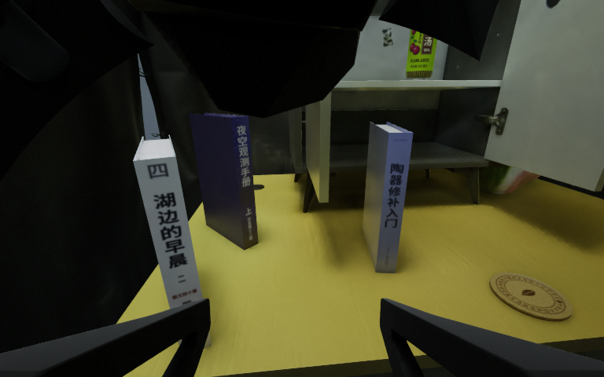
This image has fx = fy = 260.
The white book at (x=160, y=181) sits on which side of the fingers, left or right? Looks like left.
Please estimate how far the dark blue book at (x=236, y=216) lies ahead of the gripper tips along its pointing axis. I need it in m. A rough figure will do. 0.40 metres or so.
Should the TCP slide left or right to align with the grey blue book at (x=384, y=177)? The grey blue book at (x=384, y=177)? right.
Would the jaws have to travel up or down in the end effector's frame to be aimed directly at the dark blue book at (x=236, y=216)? Shift down.
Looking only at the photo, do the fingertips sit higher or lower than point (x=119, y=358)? In the photo, the fingertips appear higher than point (x=119, y=358).
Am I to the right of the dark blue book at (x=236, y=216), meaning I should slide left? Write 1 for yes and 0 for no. 1
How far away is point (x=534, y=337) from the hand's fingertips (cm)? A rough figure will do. Point (x=534, y=337) is 40 centimetres away.
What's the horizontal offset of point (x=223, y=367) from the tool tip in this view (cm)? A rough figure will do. My estimate is 9 centimetres to the left.
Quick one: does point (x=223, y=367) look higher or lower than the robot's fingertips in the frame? Point (x=223, y=367) is lower in the frame.
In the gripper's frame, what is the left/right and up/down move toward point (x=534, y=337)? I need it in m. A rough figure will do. Shift 0.31 metres to the right and 0.17 metres down.
